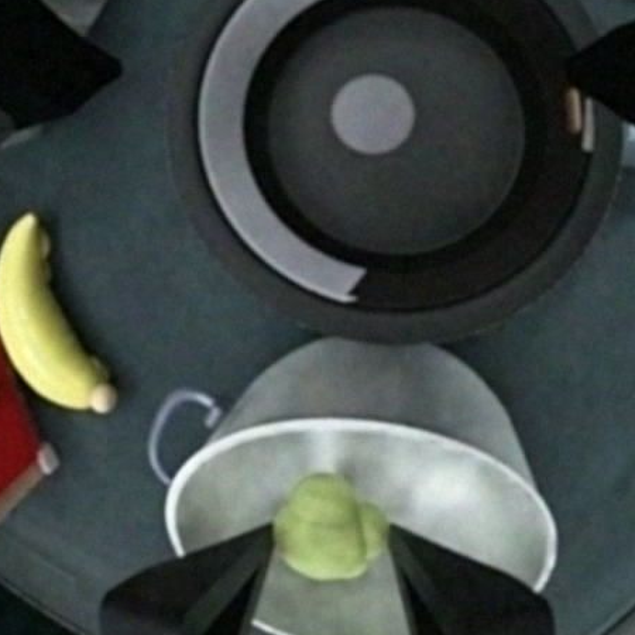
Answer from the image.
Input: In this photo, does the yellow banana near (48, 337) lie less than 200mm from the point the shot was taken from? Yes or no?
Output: yes
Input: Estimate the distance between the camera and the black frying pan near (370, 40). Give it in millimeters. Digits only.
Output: 103
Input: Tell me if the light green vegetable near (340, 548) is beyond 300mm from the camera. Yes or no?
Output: no
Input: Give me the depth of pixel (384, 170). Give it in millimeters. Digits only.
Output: 117
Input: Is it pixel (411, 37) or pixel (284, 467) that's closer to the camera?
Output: pixel (411, 37)
